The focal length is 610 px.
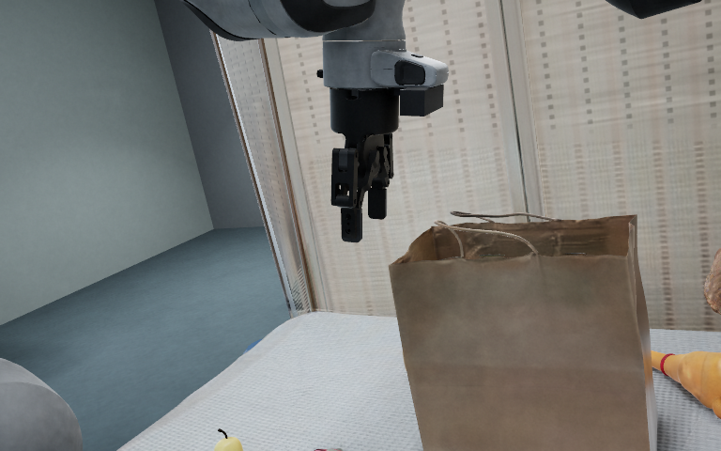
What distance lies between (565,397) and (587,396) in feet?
0.081

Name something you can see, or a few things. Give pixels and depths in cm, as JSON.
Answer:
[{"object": "brown paper bag", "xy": [532, 290], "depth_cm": 68.7}]

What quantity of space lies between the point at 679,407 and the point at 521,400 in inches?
10.05

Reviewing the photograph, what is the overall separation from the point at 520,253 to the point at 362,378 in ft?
1.312

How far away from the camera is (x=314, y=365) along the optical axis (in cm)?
114.6

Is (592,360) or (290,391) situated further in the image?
(290,391)

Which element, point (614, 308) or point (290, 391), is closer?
point (614, 308)

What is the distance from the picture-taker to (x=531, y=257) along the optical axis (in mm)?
681

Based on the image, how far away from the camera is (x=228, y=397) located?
1.085 metres

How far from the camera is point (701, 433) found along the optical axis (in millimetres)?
756

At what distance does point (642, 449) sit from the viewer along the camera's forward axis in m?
0.668

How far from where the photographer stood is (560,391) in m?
0.701

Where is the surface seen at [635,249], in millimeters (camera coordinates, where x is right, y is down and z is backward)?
(333, 29, -735)

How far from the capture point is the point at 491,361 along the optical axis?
28.55 inches

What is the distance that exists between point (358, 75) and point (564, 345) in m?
0.377

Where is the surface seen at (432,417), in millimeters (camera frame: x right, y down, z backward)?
(93, 248, -783)

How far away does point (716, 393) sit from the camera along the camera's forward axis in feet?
2.559

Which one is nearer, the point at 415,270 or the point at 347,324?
the point at 415,270
